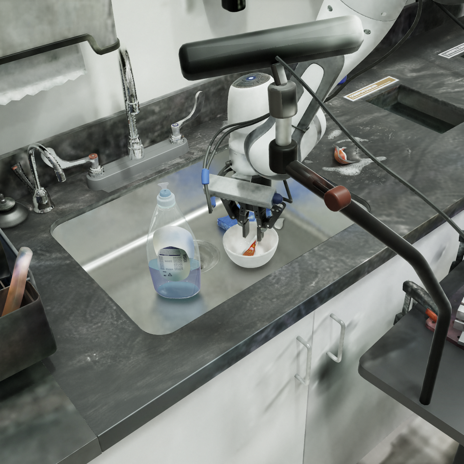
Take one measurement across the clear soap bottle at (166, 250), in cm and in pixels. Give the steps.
Actual span ≈ 10.3 cm
Opposite edges: (146, 254), (198, 246)
Span in pixels = √((198 − 146)² + (254 − 246)²) = 53 px
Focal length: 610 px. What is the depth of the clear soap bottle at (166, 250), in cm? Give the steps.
Depth = focal length × actual span / span in pixels = 610 × 10.3 / 53 = 118.5 cm
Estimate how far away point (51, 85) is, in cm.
102.0
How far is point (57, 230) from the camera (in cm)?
120.7
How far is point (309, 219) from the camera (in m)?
1.379
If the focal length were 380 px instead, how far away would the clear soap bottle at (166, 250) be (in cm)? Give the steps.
Depth = focal length × actual span / span in pixels = 380 × 10.3 / 53 = 73.8 cm
